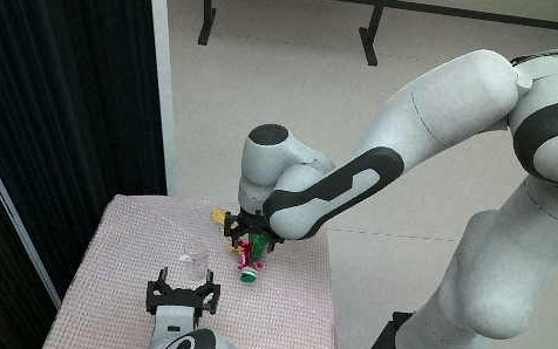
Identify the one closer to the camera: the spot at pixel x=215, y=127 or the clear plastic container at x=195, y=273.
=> The clear plastic container at x=195, y=273.
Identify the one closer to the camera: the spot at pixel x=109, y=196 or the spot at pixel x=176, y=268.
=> The spot at pixel x=176, y=268.
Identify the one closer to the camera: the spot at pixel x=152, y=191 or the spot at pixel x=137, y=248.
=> The spot at pixel x=137, y=248.
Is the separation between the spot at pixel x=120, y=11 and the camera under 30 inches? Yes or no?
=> No.
